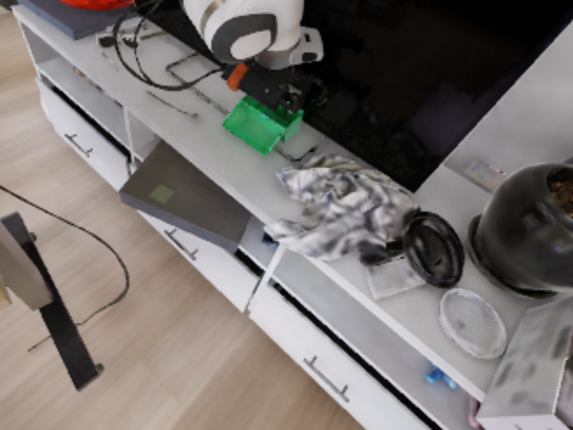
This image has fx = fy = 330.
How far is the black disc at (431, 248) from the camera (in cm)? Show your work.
Physical size ~ 13.5 cm
Edge pixels: (406, 227), (462, 274)
Size in pixels = sqrt((462 - 406)**2 + (274 - 227)**2) = 73 px
Depth = focal length * physical size / size in pixels = 330 * 13.5 / 73 = 61.0 cm
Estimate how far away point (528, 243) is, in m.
0.558
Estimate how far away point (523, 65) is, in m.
0.496
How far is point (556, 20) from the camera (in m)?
0.449
